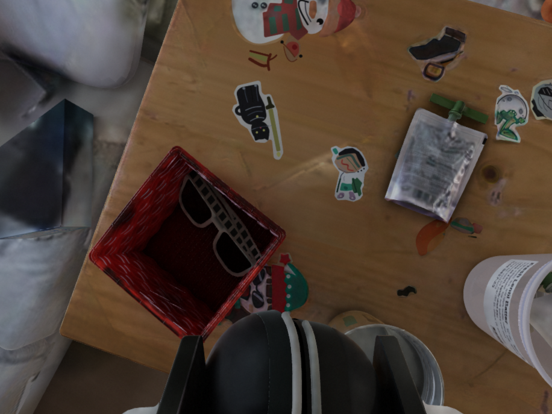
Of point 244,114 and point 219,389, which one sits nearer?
point 219,389

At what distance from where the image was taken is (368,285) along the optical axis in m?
0.416

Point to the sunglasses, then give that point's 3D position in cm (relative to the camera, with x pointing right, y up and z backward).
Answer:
(231, 236), at (-4.5, -2.9, -38.3)

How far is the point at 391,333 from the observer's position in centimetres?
37.6

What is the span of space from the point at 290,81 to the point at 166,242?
0.759 feet

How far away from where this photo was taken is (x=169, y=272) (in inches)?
16.74

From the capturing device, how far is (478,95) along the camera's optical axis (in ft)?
1.388

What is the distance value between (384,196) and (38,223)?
0.835 meters

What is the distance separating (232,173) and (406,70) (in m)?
0.231

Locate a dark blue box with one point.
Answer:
[56, 170]

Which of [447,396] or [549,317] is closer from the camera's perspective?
[549,317]

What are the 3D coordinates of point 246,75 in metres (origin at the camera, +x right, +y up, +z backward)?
(-0.034, 0.152, -0.439)

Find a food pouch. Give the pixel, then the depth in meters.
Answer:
(431, 138), 0.408 meters

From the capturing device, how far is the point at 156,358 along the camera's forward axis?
0.423 metres

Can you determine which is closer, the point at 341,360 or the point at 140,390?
the point at 341,360

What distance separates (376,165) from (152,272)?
0.268 meters

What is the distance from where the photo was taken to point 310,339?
0.112 meters

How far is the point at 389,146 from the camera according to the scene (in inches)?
16.72

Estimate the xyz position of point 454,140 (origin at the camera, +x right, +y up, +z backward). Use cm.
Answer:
(19.3, 7.2, -40.8)

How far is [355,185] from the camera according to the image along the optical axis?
424 mm
